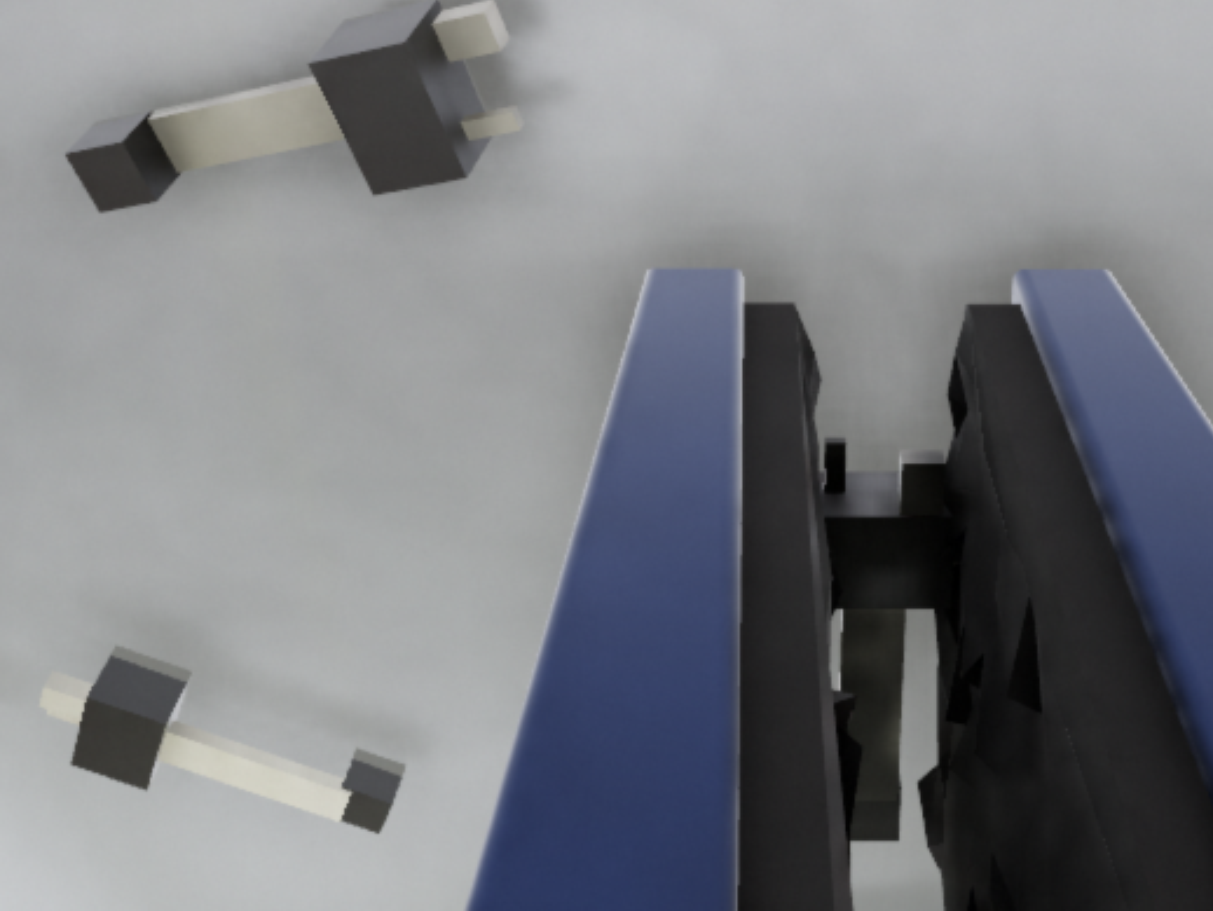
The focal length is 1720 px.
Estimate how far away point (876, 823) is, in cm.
7.2
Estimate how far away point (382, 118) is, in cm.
6.4
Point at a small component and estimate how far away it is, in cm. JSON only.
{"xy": [113, 741], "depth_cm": 8.8}
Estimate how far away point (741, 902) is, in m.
0.04
